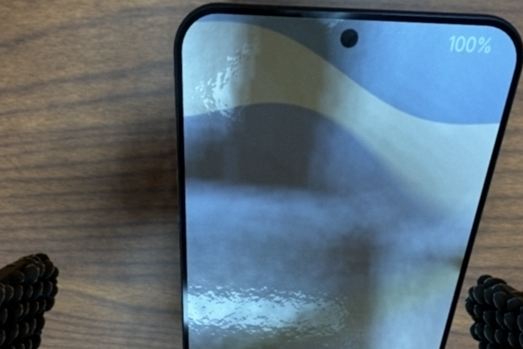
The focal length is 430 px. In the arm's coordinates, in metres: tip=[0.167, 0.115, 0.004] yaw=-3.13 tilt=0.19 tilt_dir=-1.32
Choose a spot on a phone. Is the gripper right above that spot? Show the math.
Phone: pixel (325, 227)
Where the gripper would land: (266, 260)
Gap right in the image: about 0.015 m
Gap up in the image: about 0.011 m
Image right, in the arm's axes = (cos(yaw), sin(yaw)) = (cos(-3.13), sin(-3.13)) = (-1.000, -0.012)
Image up, in the arm's axes = (-sin(yaw), cos(yaw)) = (0.012, -1.000)
Move = gap right * image right + gap up * image up = 0.015 * (-1.000, -0.012) + 0.011 * (0.012, -1.000) = (-0.015, -0.011) m
Goal = tip + move = (0.167, 0.115) + (-0.015, -0.011) = (0.152, 0.104) m
Length of the move = sqrt((-0.015)^2 + (-0.011)^2) = 0.019 m
Lined up (within 0.02 m)? 0.019 < 0.02, so yes
